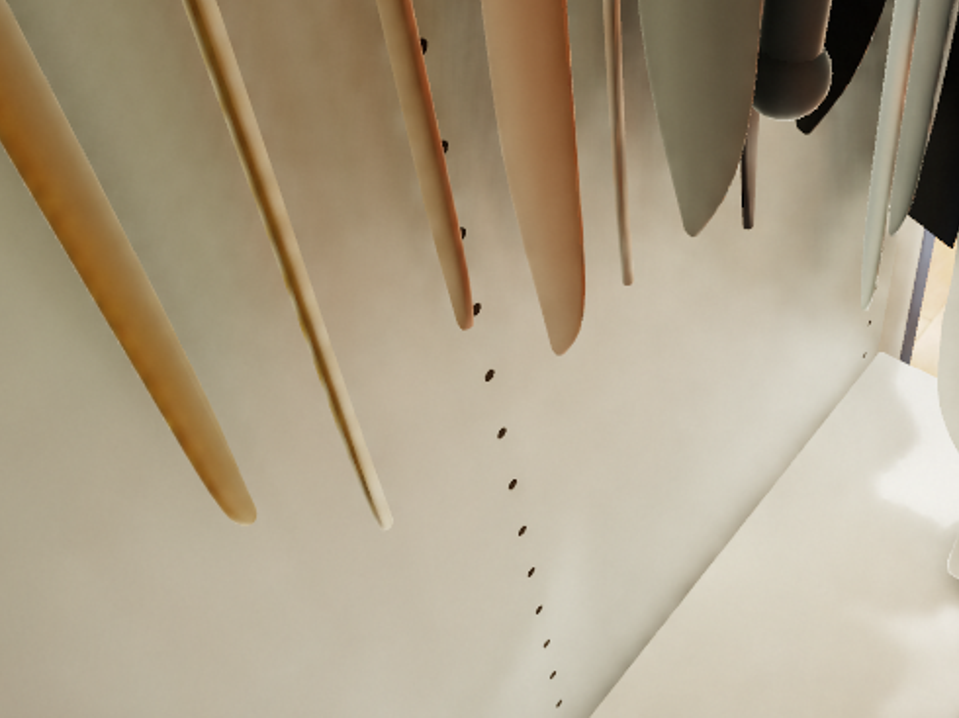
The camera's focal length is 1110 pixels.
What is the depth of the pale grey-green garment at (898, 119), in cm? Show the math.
Actual size ≈ 2.4 cm
Opposite edges: (878, 115), (929, 125)
Size in pixels = √((929 - 878)² + (125 - 115)²) = 52 px
Depth = focal length × actual size / size in pixels = 1110 × 2.4 / 52 = 51.2 cm
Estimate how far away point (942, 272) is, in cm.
204.7
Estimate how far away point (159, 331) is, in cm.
19.7
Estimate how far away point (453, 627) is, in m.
0.432
